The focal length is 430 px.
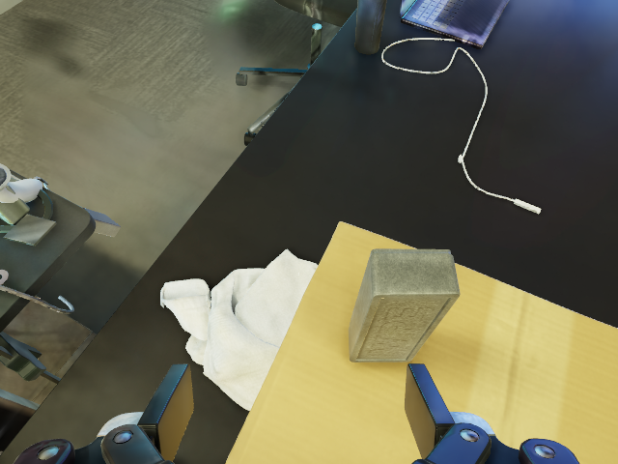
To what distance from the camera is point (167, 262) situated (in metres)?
0.679

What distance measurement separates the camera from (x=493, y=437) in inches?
5.19

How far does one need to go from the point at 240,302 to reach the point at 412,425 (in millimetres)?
482

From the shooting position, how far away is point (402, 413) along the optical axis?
0.326 meters

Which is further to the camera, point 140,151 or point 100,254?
point 140,151

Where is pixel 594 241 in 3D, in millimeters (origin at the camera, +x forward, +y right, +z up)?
(725, 480, -15)

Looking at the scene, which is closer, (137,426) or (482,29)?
(137,426)

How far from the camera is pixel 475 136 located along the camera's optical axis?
2.779 feet

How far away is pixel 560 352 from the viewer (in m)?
0.352

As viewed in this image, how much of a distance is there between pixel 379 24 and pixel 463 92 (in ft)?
0.745

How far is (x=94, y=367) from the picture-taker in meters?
0.590

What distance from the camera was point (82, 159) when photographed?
1.728 meters

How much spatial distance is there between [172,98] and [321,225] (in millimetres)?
1484

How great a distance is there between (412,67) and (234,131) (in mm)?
1034

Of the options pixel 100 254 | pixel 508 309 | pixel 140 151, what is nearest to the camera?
pixel 508 309

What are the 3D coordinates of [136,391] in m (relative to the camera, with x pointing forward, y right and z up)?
(0.575, -0.230, -0.213)

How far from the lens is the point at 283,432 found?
0.317 meters

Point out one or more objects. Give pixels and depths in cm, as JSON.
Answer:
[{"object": "white cable", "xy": [536, 210], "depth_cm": 74.8}, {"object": "bottle", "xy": [365, 27], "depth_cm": 91.7}, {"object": "rectangular block", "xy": [386, 291], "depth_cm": 24.0}]
